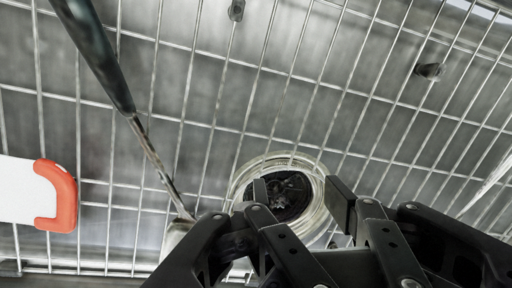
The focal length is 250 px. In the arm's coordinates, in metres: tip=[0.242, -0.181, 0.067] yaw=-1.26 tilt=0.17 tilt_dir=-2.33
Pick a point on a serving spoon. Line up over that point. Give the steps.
Serving spoon: pixel (79, 27)
Where the gripper would land: (266, 132)
Error right in the image ≈ -0.131 m
Error up in the image ≈ 0.103 m
Image right, in the arm's axes = (cos(yaw), sin(yaw)) = (cos(-1.26), sin(-1.26)) = (0.306, -0.952)
Image up, in the arm's axes = (-sin(yaw), cos(yaw)) = (0.952, 0.306)
Move = error right · image right + error up · image up = -0.131 · (0.306, -0.952) + 0.103 · (0.952, 0.306) = (0.058, 0.156) m
Target = tip + move = (0.242, -0.181) + (0.058, 0.156) = (0.300, -0.025) m
Length of the move = √(0.058² + 0.156²) = 0.166 m
Lined up before moving (within 0.02 m)? 0.166 ≥ 0.02, so no
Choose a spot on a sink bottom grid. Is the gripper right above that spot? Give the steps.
Sink bottom grid: pixel (432, 74)
Where the gripper would land: (266, 132)
Error right in the image ≈ 0.148 m
Error up in the image ≈ 0.061 m
Image right, in the arm's axes = (cos(yaw), sin(yaw)) = (cos(-1.26), sin(-1.26)) = (0.306, -0.952)
Image up, in the arm's axes = (-sin(yaw), cos(yaw)) = (0.952, 0.306)
Move = error right · image right + error up · image up = 0.148 · (0.306, -0.952) + 0.061 · (0.952, 0.306) = (0.103, -0.122) m
Target = tip + move = (0.242, -0.181) + (0.103, -0.122) = (0.345, -0.303) m
Length of the move = √(0.103² + (-0.122)²) = 0.160 m
Lined up (within 0.02 m)? 0.160 ≥ 0.02, so no
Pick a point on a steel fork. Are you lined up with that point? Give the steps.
Steel fork: pixel (502, 169)
Where the gripper would land: (266, 132)
Error right in the image ≈ 0.269 m
Error up in the image ≈ -0.050 m
Image right, in the arm's axes = (cos(yaw), sin(yaw)) = (cos(-1.26), sin(-1.26)) = (0.306, -0.952)
Image up, in the arm's axes = (-sin(yaw), cos(yaw)) = (0.952, 0.306)
Move = error right · image right + error up · image up = 0.269 · (0.306, -0.952) + (-0.050) · (0.952, 0.306) = (0.035, -0.271) m
Target = tip + move = (0.242, -0.181) + (0.035, -0.271) = (0.277, -0.452) m
Length of the move = √(0.035² + (-0.271)²) = 0.273 m
Lined up (within 0.02 m)? 0.273 ≥ 0.02, so no
